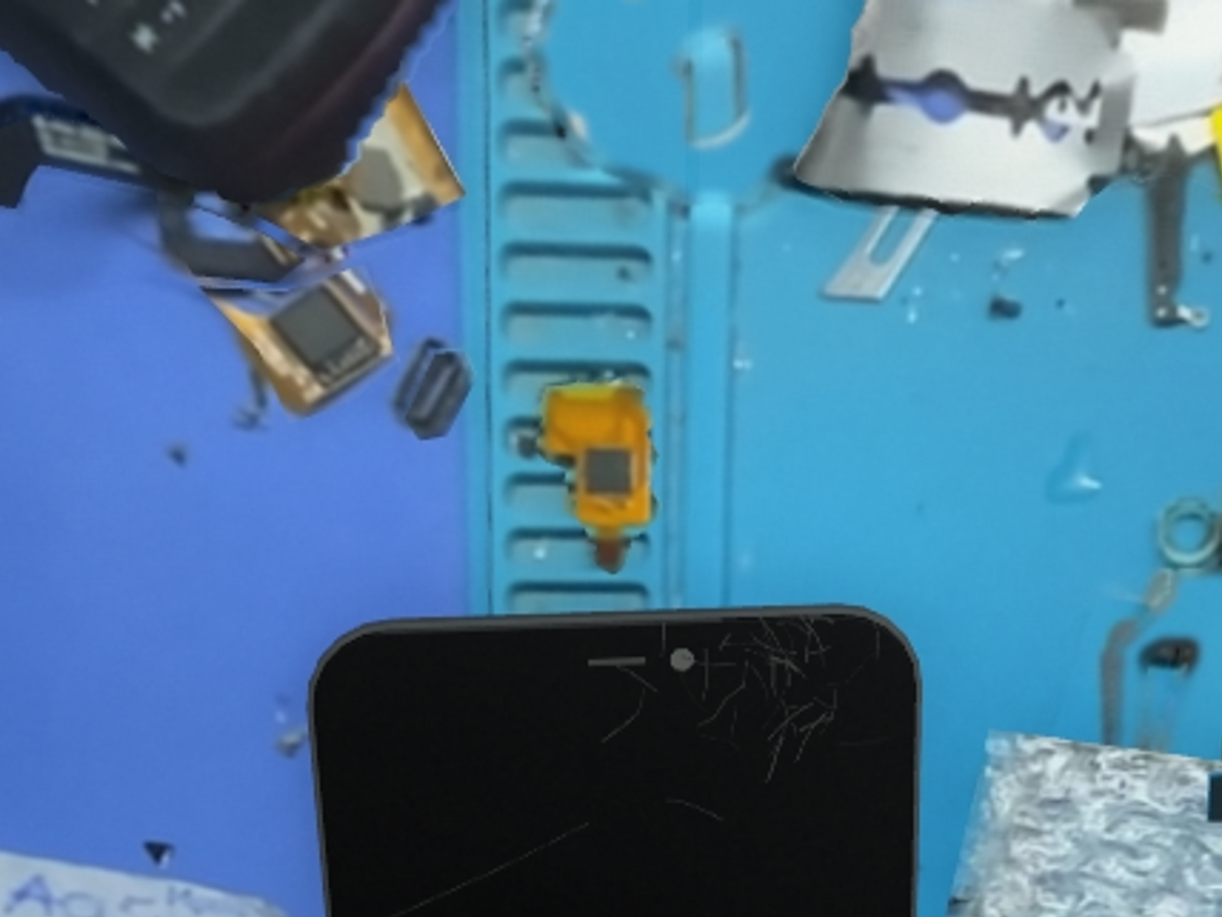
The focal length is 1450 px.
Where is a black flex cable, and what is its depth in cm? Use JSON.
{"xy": [32, 135], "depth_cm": 15.2}
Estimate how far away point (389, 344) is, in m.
0.161
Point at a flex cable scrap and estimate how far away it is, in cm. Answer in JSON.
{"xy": [304, 344], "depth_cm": 16.0}
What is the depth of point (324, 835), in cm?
17.1
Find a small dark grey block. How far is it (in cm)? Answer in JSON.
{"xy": [455, 375], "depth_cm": 16.3}
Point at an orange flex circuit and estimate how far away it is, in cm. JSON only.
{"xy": [618, 469], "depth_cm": 16.5}
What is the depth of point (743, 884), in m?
0.177
